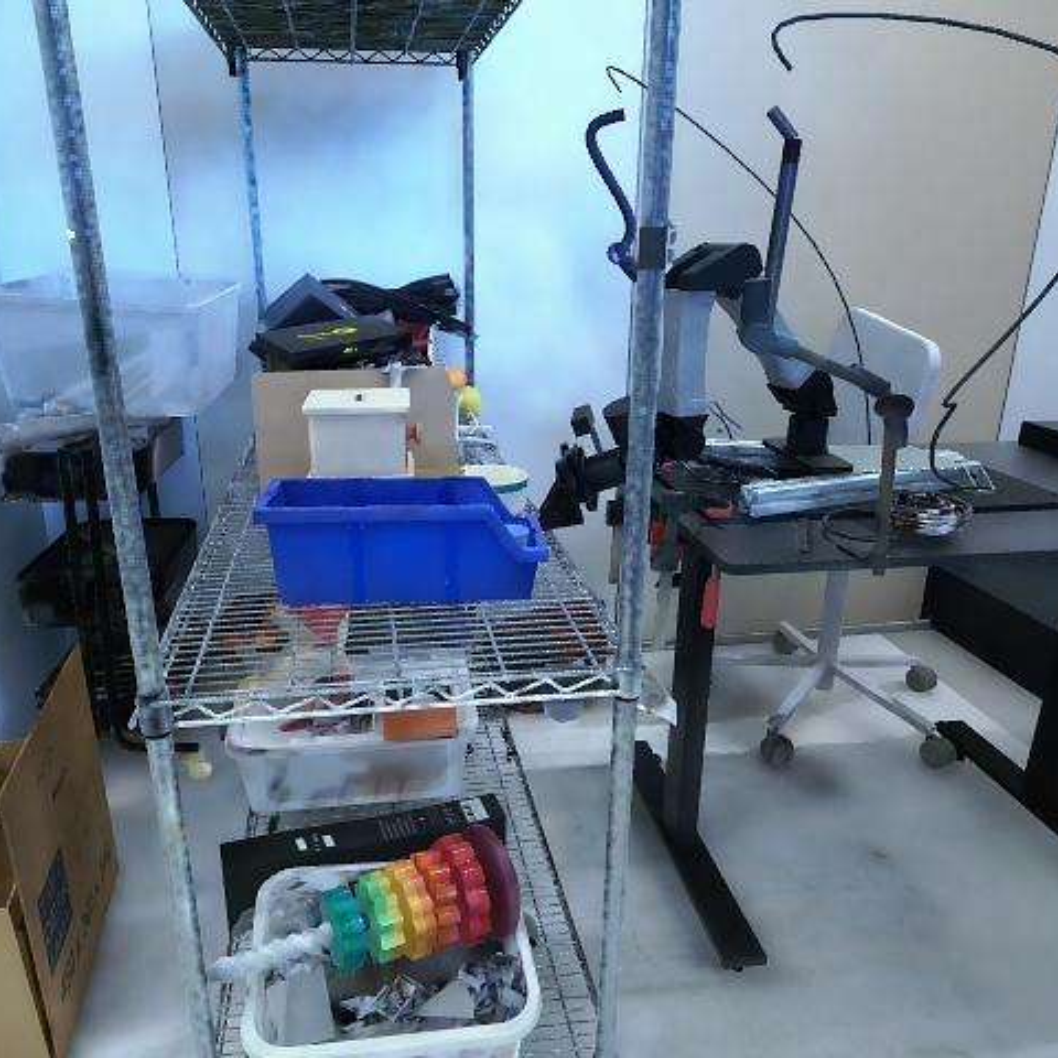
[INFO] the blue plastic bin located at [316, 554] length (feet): 1.1
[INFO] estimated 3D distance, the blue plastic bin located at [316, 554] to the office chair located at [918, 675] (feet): 6.1
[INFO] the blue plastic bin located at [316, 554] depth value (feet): 3.5
